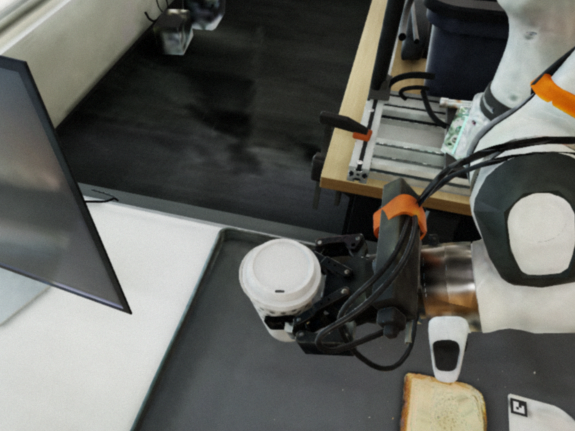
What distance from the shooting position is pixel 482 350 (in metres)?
0.61

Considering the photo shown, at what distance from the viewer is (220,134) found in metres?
2.09

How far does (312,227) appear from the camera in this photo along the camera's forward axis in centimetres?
171.5

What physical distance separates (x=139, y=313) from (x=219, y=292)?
119mm

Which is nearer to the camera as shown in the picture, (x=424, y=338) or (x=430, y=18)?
(x=424, y=338)

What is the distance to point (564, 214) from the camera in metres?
0.32

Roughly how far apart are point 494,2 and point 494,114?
0.881 feet

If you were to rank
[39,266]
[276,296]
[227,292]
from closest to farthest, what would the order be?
[276,296] < [39,266] < [227,292]

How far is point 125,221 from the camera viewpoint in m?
0.75

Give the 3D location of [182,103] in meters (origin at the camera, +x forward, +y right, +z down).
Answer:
(2.259, -0.545, -0.584)

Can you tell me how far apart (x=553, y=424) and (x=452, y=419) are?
127 millimetres

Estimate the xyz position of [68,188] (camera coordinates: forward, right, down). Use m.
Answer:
(0.372, -0.190, -0.023)

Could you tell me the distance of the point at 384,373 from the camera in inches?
22.85

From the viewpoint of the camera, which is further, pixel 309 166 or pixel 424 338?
pixel 309 166

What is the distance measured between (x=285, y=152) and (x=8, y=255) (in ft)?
5.14

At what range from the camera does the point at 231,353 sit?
594 mm

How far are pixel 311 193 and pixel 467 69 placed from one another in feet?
3.26

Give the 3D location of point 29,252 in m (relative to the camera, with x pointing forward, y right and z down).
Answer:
(0.493, -0.298, 0.043)

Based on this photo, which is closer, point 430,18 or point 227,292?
point 227,292

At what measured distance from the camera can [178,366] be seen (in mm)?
580

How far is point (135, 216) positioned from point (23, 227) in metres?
0.31

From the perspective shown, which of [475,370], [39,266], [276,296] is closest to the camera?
[276,296]

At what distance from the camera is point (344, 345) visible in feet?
1.07
